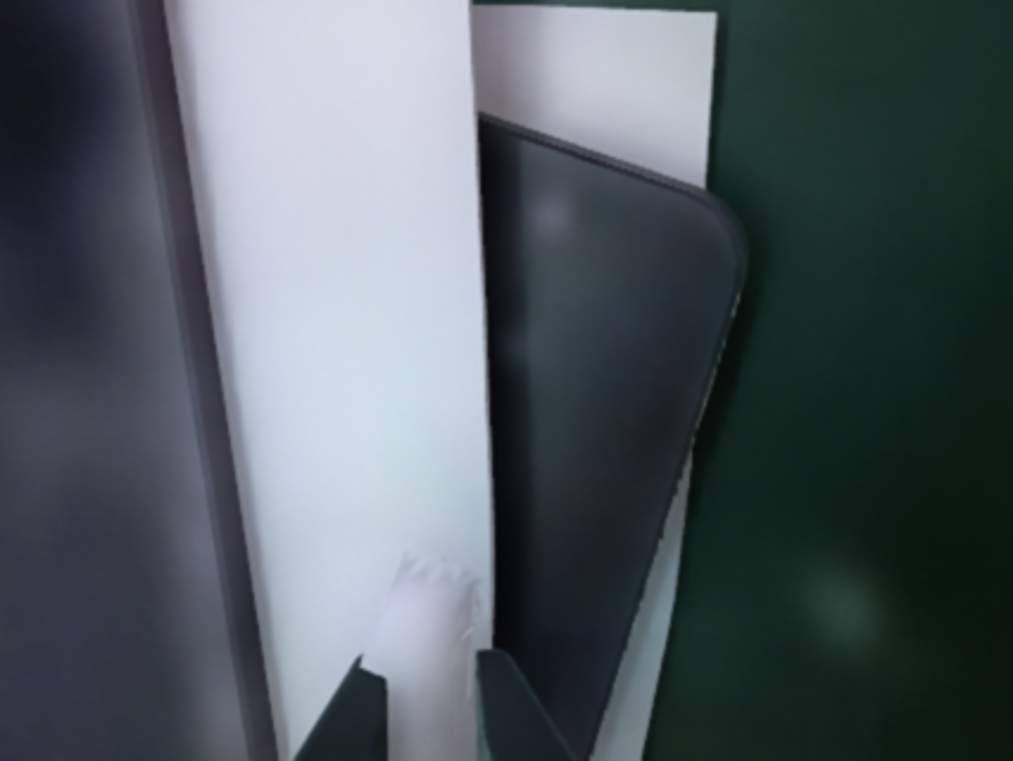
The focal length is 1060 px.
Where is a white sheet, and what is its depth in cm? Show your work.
Position in the image: (533, 55)
Endpoints: (589, 149), (595, 7)
Size in pixels = sqrt((595 - 589)^2 + (149 - 7)^2) = 142 px
Physical size ≈ 1.3 cm
Depth = focal length * physical size / size in pixels = 1060 * 1.3 / 142 = 9.7 cm
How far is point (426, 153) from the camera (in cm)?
9.5
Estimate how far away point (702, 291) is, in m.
0.098
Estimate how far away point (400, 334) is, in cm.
10.1
